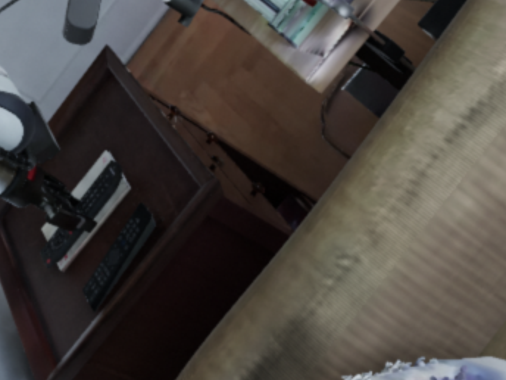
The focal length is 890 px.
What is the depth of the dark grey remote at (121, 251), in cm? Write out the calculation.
Actual span ~ 17.5 cm
Edges: (88, 303), (149, 211)
Span in pixels = sqrt((149 - 88)**2 + (303 - 211)**2) = 110 px
Depth = focal length * actual span / span in pixels = 890 * 17.5 / 110 = 141.6 cm
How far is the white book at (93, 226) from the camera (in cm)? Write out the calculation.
Actual span ~ 18.9 cm
Edges: (61, 270), (127, 181)
Span in pixels = sqrt((127 - 61)**2 + (270 - 181)**2) = 111 px
Depth = focal length * actual span / span in pixels = 890 * 18.9 / 111 = 151.5 cm
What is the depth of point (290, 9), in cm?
120.6
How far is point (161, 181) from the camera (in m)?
1.40
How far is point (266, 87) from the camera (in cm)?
237.2
